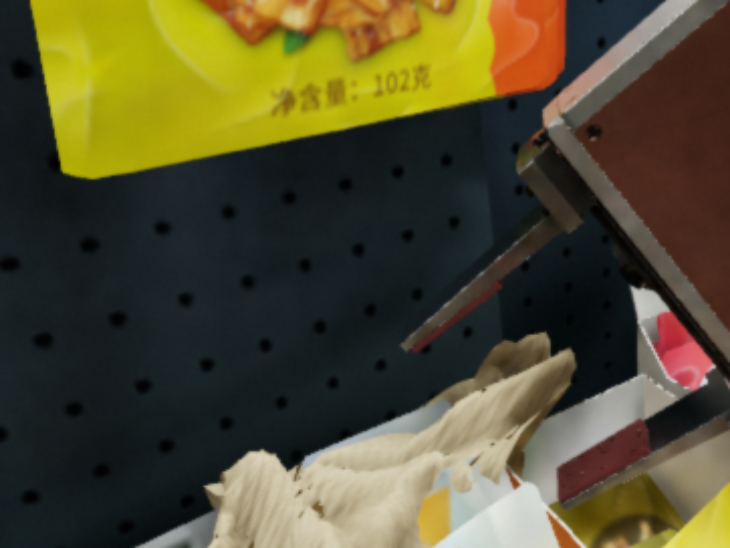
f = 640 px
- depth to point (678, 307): 20 centimeters
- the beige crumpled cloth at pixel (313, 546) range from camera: 18 centimeters
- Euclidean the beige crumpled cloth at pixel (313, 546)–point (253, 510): 3 centimeters
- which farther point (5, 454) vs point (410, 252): point (410, 252)
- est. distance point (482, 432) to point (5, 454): 18 centimeters
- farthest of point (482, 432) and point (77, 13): point (482, 432)
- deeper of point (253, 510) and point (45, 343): point (45, 343)
